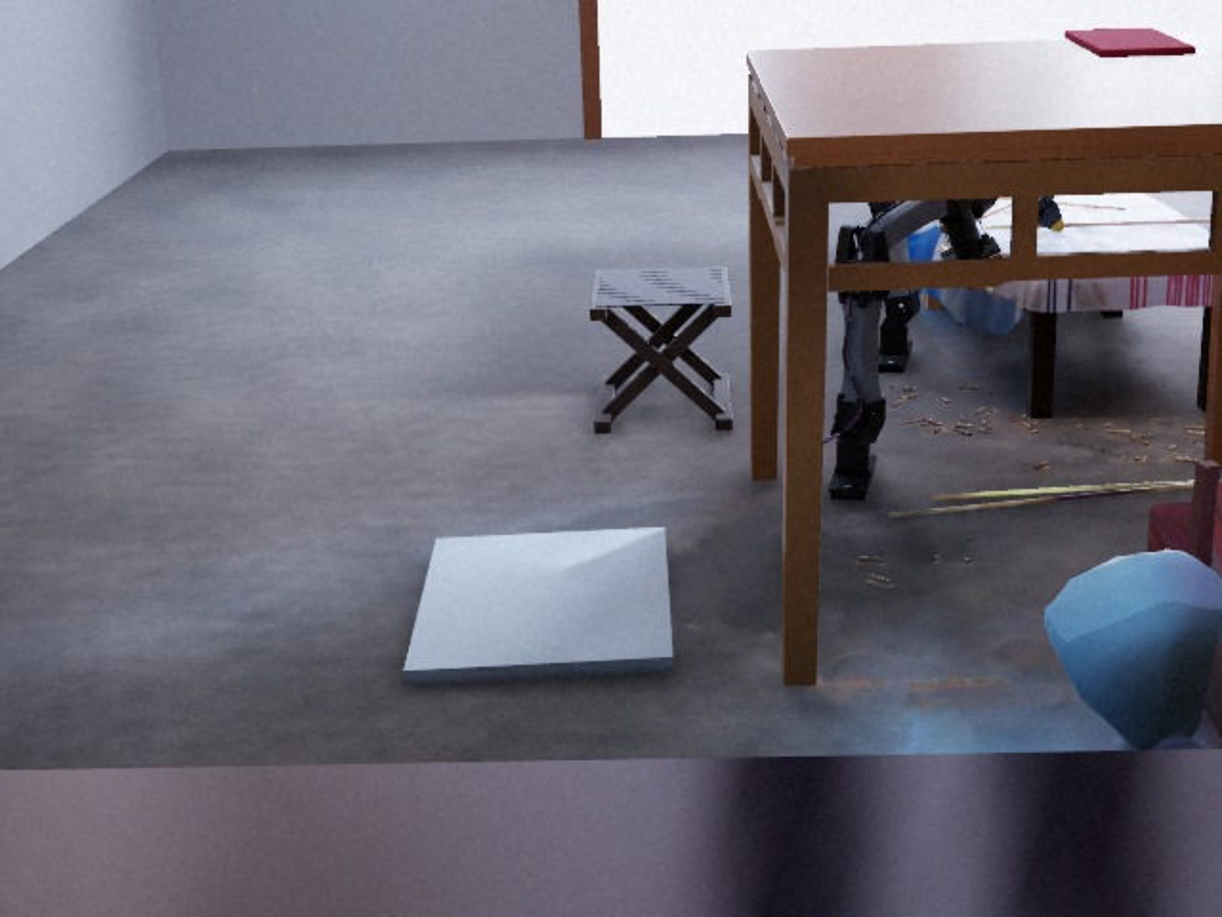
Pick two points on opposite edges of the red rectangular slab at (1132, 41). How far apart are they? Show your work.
Actual span ≈ 17.0 cm
Endpoints: (1077, 44), (1181, 40)
Span in the image = √((1181 − 1077)² + (44 − 40)²) = 104 px
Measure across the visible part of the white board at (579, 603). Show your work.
Actual span ≈ 40.0 cm
Endpoints: (418, 612), (669, 599)
Span in the image = √((669 − 418)² + (612 − 599)²) = 251 px
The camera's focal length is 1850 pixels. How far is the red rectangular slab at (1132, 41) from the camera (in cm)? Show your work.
Depth = focal length × actual span / span in the image = 1850 × 17.0 / 104 = 302.4 cm
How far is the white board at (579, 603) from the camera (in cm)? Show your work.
Depth = focal length × actual span / span in the image = 1850 × 40.0 / 251 = 294.8 cm
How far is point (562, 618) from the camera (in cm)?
288.7
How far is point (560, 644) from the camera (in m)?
2.795
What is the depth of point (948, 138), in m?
2.421
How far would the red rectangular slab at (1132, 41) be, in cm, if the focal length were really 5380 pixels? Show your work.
Depth = focal length × actual span / span in the image = 5380 × 17.0 / 104 = 879.4 cm
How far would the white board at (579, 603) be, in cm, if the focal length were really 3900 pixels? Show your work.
Depth = focal length × actual span / span in the image = 3900 × 40.0 / 251 = 621.5 cm
